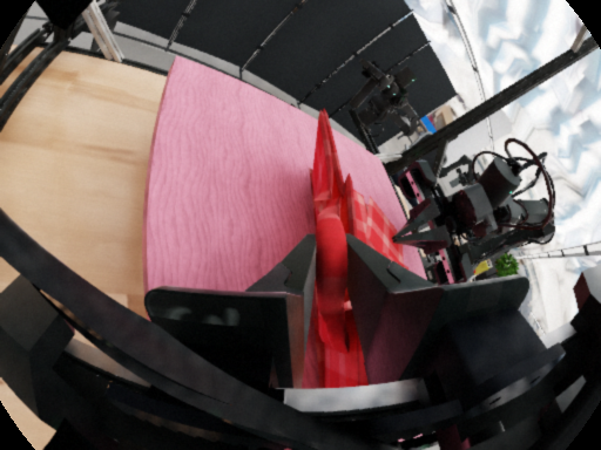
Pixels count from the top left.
Along the camera's viewing axis, the spot at pixel (260, 138) is 22.1 centimetres out.
Along the camera's viewing axis, the spot at pixel (292, 286) is 6.2 centimetres out.
Along the camera's viewing axis, the spot at pixel (141, 101) is 24.7 centimetres out.
